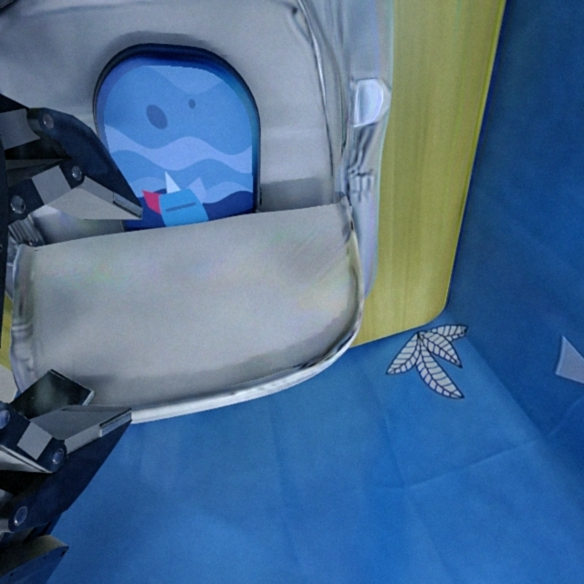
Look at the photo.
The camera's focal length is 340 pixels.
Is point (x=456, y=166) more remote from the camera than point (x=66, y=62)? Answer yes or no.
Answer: yes
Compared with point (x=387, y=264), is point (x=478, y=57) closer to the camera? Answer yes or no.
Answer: yes
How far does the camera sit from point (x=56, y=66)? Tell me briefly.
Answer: The distance between the lens and point (x=56, y=66) is 20.9 cm.
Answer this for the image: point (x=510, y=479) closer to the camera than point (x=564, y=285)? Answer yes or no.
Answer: no
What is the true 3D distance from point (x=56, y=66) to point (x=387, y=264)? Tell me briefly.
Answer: The actual distance between point (x=56, y=66) and point (x=387, y=264) is close to 37.5 cm.
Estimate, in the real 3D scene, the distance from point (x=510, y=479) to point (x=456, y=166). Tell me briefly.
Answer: The distance of point (x=510, y=479) from point (x=456, y=166) is about 36.3 cm.
